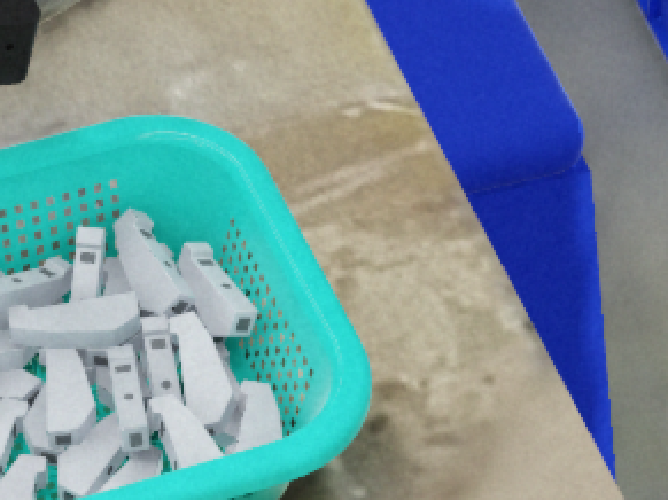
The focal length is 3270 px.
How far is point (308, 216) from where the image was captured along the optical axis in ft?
3.652

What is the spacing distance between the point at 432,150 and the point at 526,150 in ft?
1.309

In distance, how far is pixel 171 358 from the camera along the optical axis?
1.040m

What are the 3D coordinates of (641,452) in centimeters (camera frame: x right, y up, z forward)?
(18.7, -12.3, 198.7)

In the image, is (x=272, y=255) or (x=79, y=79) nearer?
(x=272, y=255)

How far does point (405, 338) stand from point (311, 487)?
0.071 m

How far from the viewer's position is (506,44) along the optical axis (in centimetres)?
157.0

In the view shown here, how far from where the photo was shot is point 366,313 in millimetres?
1083

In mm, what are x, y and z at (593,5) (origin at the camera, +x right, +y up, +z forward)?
(179, 169, 2268)

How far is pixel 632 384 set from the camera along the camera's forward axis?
202.5 cm

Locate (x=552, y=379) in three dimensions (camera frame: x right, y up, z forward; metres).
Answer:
(0.071, -0.042, 1.063)

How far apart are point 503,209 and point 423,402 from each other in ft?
1.651

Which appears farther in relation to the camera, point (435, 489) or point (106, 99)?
point (106, 99)

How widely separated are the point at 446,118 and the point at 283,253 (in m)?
0.518

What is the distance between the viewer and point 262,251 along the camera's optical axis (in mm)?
1037

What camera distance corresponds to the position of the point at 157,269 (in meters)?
1.052

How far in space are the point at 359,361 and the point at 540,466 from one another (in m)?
0.081

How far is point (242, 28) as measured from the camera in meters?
1.179

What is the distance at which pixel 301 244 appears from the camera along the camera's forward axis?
40.43 inches

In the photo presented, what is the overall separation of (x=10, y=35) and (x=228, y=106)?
0.572 feet
